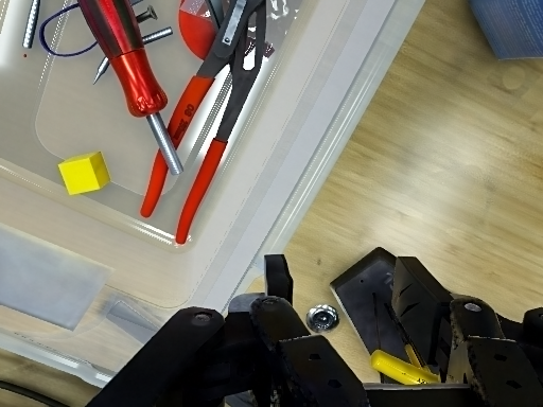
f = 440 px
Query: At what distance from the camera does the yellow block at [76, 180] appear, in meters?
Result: Around 0.335 m.
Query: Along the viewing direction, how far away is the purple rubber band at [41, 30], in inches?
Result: That's 12.6 in.
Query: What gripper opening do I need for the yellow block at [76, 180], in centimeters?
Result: Probably around 3.3 cm.
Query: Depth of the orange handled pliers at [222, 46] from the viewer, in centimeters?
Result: Its depth is about 30.5 cm.
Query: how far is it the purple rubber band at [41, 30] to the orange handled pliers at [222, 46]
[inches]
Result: I get 5.3 in.
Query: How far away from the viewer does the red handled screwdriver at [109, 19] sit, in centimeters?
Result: Around 28.8 cm.
